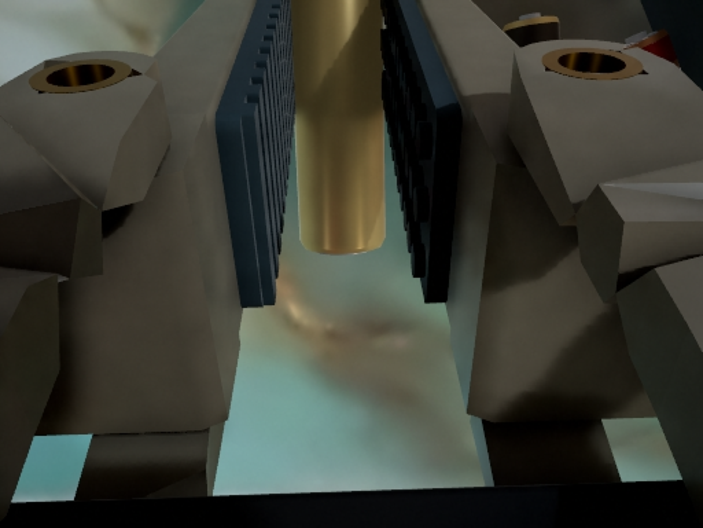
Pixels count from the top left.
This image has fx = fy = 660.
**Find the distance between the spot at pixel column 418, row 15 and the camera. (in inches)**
roughly 2.9 inches

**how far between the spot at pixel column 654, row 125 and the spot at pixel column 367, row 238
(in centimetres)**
roughly 7.0 centimetres

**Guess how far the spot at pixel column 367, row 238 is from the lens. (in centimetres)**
roughly 10.2 centimetres

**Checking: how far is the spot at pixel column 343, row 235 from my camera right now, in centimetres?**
roughly 10.0 centimetres

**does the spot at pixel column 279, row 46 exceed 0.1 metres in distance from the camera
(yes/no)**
no

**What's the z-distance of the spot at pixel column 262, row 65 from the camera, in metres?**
roughly 0.061 metres

